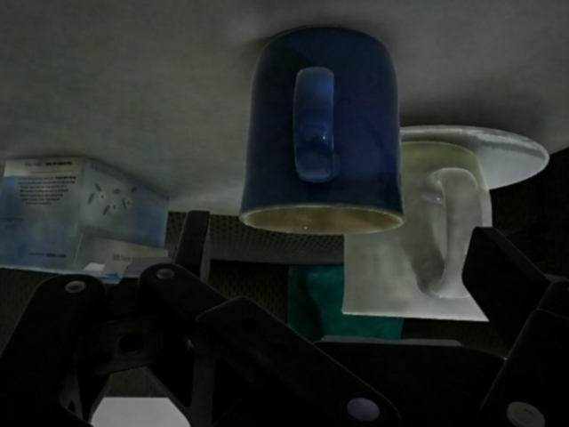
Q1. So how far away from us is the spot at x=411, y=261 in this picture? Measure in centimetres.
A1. approx. 25.1 centimeters

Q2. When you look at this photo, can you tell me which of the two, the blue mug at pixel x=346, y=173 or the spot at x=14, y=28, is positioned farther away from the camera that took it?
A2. the spot at x=14, y=28

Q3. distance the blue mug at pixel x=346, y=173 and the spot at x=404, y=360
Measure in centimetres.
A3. approx. 7.6 centimeters

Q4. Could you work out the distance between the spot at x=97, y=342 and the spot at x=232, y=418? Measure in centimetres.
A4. approx. 4.2 centimeters

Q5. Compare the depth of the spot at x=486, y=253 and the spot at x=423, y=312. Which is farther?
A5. the spot at x=423, y=312

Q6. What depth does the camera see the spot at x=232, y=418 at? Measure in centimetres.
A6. approx. 7.9 centimeters

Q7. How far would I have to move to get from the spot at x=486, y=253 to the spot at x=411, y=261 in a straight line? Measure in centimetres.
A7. approx. 10.0 centimeters

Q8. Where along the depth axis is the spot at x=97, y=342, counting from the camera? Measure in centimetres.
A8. approx. 10.6 centimeters

